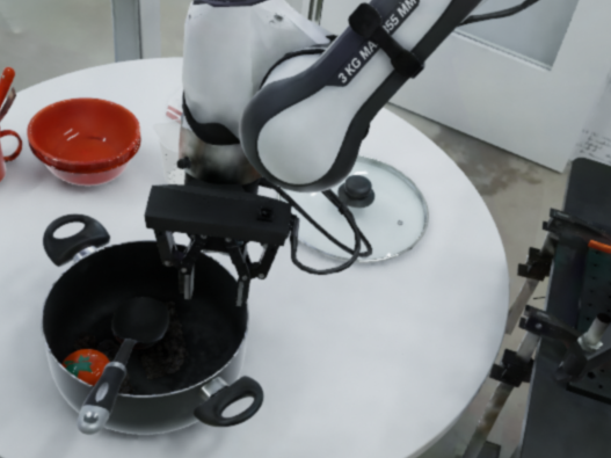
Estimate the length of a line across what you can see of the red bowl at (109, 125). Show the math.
Physical span ~ 16.1 cm
Edges: (26, 133), (139, 133)
Span in the image = 139 - 26 = 113 px
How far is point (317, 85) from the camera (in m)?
0.643
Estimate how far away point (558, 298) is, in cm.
107.5
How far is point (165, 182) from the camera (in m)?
1.304
